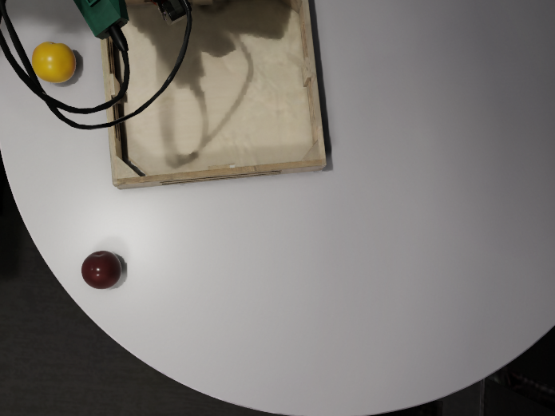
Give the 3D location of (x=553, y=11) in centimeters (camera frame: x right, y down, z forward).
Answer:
(43.6, -31.0, 95.8)

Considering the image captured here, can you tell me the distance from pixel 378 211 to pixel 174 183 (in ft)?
1.01

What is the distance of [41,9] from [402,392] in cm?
78.2

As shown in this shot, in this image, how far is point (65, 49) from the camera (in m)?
0.84

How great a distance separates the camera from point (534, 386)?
4.718 feet

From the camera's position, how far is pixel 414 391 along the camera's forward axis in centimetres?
88.8

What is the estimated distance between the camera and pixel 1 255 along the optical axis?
1.58 meters

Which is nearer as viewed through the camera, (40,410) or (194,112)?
(194,112)

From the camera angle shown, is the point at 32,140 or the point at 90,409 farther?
the point at 90,409

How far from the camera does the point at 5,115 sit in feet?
2.88

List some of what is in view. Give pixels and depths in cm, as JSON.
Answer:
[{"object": "round yellow fruit", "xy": [47, 56], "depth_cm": 83.2}, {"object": "dark red plum", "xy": [104, 270], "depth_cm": 82.0}]

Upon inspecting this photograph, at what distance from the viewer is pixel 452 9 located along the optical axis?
945 millimetres

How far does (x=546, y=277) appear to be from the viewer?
36.18 inches

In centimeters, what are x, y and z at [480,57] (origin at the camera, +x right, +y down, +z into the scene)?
(31.6, -23.4, 94.2)

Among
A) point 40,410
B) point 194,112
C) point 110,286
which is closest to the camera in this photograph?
point 110,286

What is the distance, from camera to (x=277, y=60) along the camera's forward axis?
2.987ft

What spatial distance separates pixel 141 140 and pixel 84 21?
0.20m

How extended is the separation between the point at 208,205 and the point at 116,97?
0.32 metres
